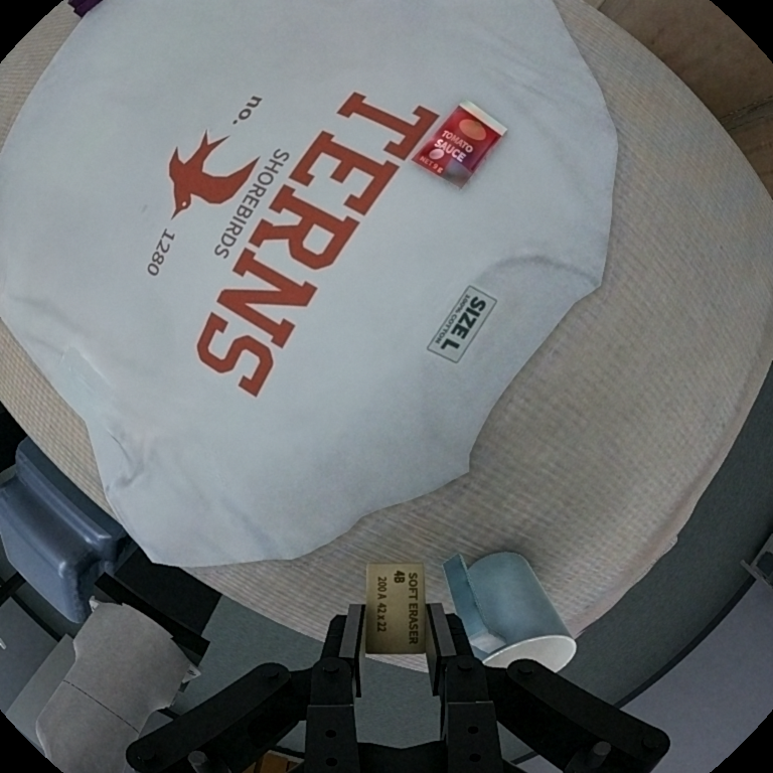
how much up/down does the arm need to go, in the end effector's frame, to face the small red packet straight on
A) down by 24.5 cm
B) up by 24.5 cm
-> B
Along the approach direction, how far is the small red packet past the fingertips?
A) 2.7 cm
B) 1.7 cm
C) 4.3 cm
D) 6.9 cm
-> D
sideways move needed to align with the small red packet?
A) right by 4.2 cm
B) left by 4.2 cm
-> A
